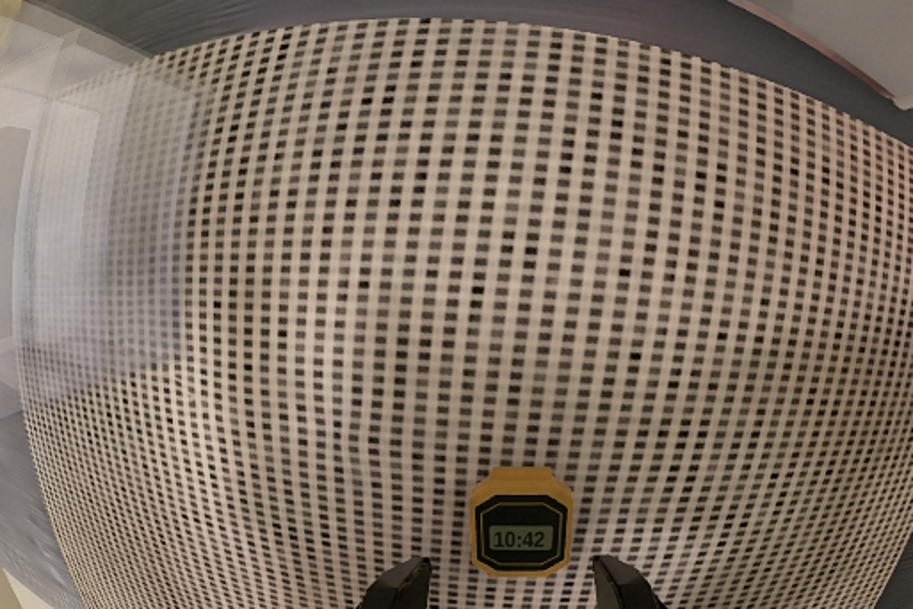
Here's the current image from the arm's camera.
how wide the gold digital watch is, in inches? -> 1.2 inches.
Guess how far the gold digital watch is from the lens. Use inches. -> 4.9 inches.
